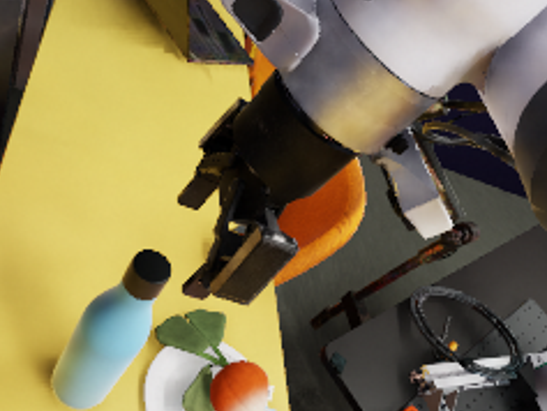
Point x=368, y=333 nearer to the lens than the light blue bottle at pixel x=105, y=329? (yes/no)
no
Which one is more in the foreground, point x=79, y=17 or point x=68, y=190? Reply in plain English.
Of point x=79, y=17 and point x=68, y=190, the lower depth value goes to point x=68, y=190.
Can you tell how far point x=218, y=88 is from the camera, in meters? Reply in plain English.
From where the picture was taken, point x=218, y=88 is about 1.147 meters away.
